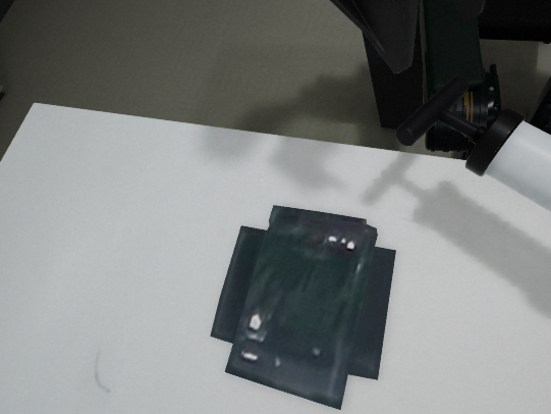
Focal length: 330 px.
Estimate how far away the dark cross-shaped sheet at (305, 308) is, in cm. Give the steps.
Actual size ≈ 15.0 cm
Opposite edges: (285, 392), (329, 213)
Size in the image = √((329 - 285)² + (392 - 213)²) = 184 px
Depth = focal length · actual size / size in the image = 330 · 15.0 / 184 = 26.9 cm
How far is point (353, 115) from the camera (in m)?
1.198
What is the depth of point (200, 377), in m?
0.287
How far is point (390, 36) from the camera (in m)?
0.167
